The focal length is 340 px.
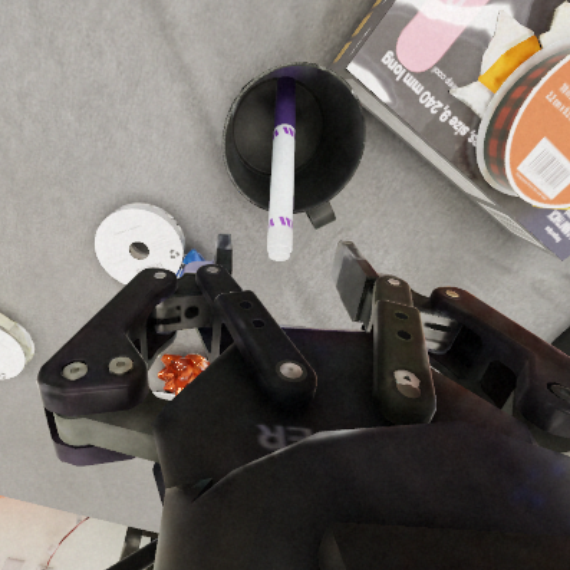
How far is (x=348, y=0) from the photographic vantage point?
251 mm

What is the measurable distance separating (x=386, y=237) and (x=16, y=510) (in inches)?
75.86

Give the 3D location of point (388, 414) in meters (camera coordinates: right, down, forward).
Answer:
(0.020, 0.027, 0.079)

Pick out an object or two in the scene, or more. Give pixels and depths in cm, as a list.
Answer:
- white marker (282,137): 21.8 cm
- orange-red ribbon spool (567,117): 23.1 cm

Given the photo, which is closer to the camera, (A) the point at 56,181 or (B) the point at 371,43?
(B) the point at 371,43

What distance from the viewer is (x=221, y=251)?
0.463 feet

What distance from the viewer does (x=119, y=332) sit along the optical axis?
8.4 cm

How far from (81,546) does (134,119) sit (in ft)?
6.172

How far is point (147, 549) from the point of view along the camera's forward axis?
0.274 feet

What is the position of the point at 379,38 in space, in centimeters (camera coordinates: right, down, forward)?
(5.4, -15.4, 21.9)

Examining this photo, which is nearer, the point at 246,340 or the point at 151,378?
the point at 246,340

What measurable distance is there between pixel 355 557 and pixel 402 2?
27.0 cm

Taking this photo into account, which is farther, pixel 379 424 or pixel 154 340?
pixel 154 340

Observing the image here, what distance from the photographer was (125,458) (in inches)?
3.23

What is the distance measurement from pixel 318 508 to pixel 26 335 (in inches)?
17.24

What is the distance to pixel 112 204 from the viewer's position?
0.296 meters

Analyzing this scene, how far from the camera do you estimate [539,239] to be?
0.312 metres

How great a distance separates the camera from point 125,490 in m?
0.525
